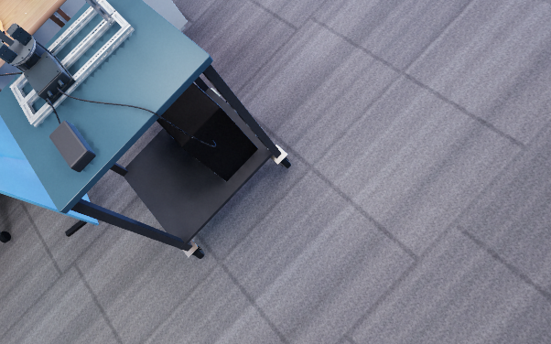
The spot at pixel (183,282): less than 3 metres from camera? Yes
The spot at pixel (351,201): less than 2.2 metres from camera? Yes
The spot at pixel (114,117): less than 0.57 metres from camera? No
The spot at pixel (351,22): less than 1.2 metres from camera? No
